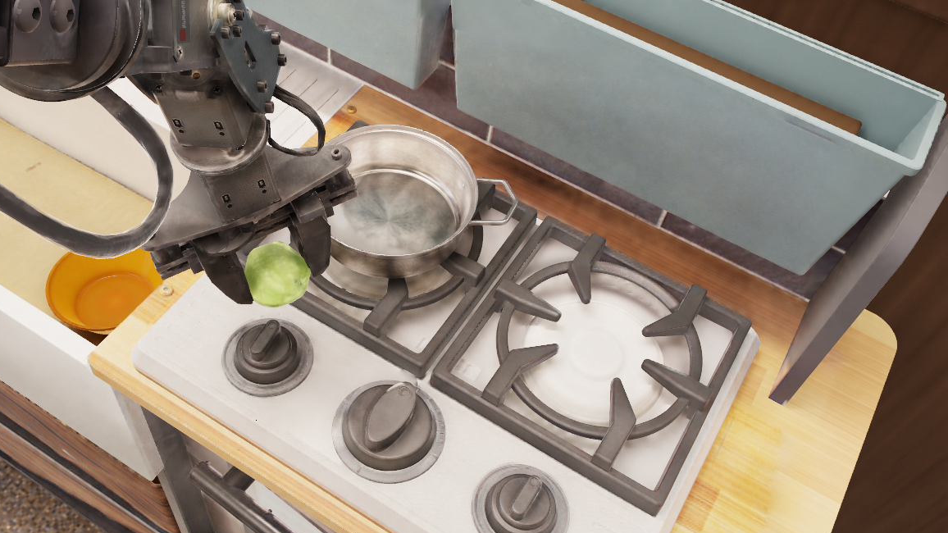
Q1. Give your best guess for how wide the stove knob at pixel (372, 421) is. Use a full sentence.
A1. The physical width of the stove knob at pixel (372, 421) comes out to 0.047 meters.

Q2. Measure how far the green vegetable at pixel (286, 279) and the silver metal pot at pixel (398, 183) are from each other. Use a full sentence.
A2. The silver metal pot at pixel (398, 183) lies at a distance from the green vegetable at pixel (286, 279) of about 0.137 meters.

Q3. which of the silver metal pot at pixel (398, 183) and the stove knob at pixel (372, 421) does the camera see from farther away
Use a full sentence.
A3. Checking the silver metal pot at pixel (398, 183) against the stove knob at pixel (372, 421), the farther from the camera turns out to be the silver metal pot.

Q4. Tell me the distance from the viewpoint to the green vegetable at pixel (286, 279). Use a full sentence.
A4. Measured from the camera, the green vegetable at pixel (286, 279) is 0.432 meters away.

